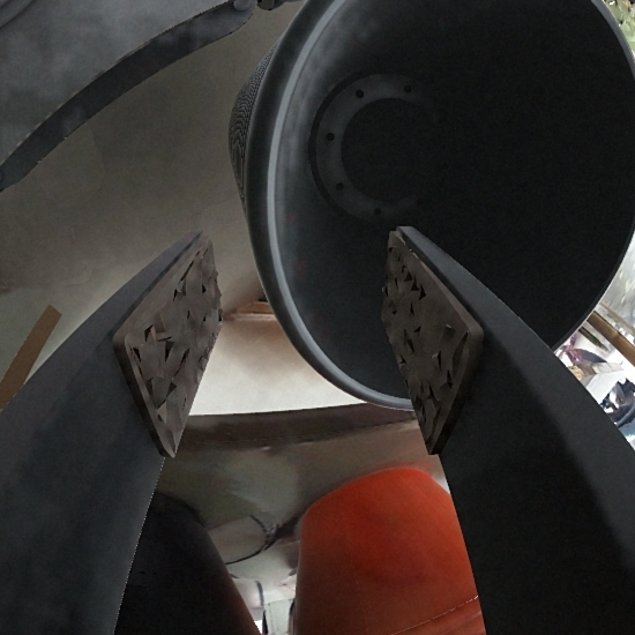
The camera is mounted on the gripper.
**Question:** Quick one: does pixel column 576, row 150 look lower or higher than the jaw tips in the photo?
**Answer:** Pixel column 576, row 150 is higher in the photo.

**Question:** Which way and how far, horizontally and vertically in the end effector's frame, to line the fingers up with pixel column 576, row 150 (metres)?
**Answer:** Go 0.227 metres right and 0.060 metres up.

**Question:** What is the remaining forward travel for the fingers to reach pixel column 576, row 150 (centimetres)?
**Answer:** Approximately 15.5 centimetres.

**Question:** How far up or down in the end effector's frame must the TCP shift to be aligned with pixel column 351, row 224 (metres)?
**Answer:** It's 0.049 metres down.

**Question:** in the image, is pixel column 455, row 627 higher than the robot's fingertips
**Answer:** No.

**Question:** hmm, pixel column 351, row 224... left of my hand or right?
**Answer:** Right.

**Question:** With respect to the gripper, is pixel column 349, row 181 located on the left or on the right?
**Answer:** Right, as far as I can tell.

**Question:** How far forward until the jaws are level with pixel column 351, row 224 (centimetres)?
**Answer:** Estimated 24.9 centimetres.

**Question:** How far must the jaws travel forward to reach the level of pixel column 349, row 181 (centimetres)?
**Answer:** Approx. 25.0 centimetres.

